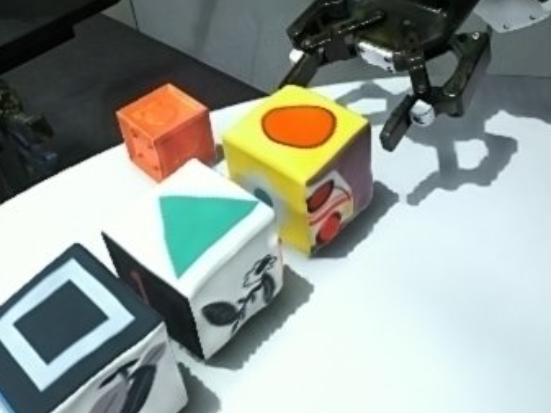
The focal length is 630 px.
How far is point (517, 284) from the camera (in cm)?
40.6
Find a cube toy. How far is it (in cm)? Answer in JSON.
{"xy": [205, 248], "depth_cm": 34.9}
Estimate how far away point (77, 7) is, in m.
0.668
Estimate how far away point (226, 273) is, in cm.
35.4
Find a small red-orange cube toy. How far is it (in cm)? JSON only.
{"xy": [180, 134], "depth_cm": 49.0}
